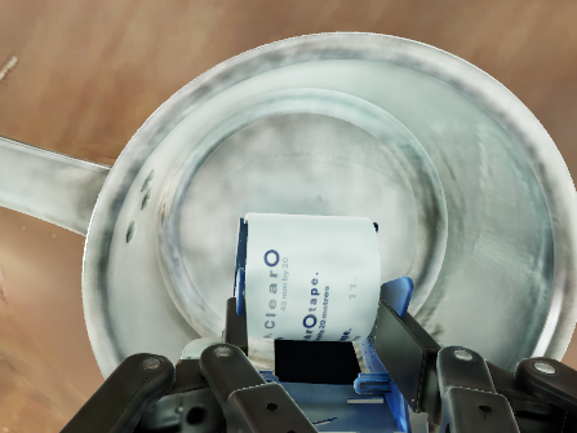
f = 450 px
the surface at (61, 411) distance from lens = 22.9 centimetres
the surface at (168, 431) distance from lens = 11.0 centimetres
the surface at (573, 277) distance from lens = 15.0 centimetres
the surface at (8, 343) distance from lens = 21.7 centimetres
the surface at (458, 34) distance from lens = 21.1 centimetres
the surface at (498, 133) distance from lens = 14.5 centimetres
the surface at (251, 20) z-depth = 19.9 centimetres
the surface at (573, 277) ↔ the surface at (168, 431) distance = 12.8 centimetres
